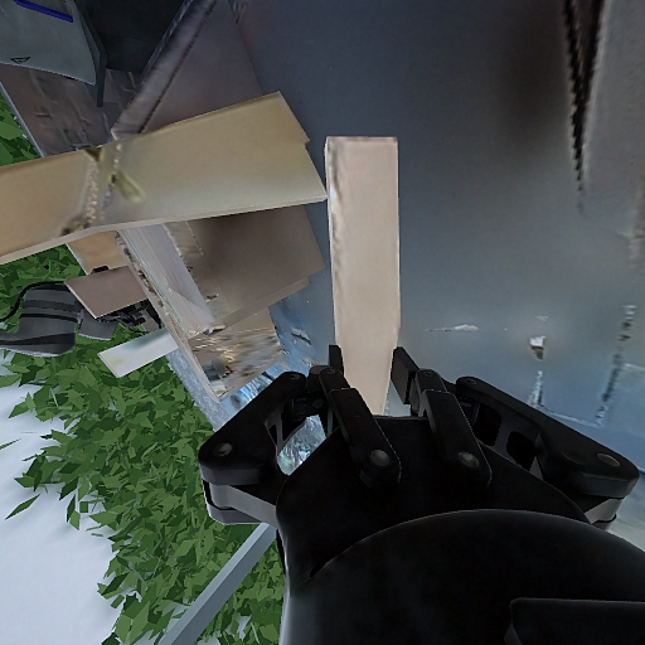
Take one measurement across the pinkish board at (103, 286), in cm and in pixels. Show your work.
Physical size ≈ 6.9 cm
Opposite edges: (98, 272), (113, 311)
Size in pixels = sqrt((113 - 98)^2 + (311 - 272)^2) = 42 px
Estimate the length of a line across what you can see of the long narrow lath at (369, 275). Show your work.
Physical size ≈ 4.1 cm
Opposite edges: (332, 276), (399, 275)
Size in pixels = sqrt((399 - 332)^2 + (276 - 275)^2) = 67 px
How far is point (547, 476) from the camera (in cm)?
7.8
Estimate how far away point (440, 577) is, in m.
0.030
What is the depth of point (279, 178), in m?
0.233
